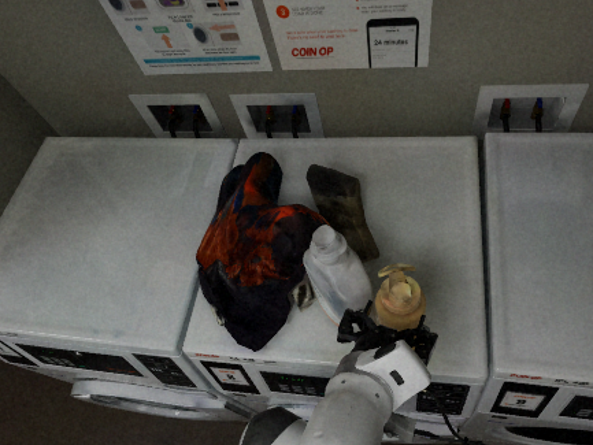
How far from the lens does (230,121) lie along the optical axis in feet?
4.976

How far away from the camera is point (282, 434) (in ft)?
1.762

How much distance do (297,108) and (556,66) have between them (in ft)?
2.476

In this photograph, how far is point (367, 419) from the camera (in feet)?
1.560

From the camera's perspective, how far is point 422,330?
0.662 meters

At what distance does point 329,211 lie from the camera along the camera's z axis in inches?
43.61

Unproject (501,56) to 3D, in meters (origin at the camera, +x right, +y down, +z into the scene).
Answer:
(0.530, -0.421, 1.117)

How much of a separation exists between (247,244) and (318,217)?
0.552 ft

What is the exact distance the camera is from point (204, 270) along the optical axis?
102.2 cm

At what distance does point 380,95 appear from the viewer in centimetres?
130.0

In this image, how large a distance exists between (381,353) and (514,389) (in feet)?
1.806

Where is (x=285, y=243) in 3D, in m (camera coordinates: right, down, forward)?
(-0.019, 0.045, 0.911)

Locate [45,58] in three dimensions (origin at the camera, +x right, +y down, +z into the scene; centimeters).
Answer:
(-75.4, -49.4, 142.6)

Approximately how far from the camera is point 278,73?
130.3 centimetres

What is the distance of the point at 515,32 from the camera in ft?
3.460
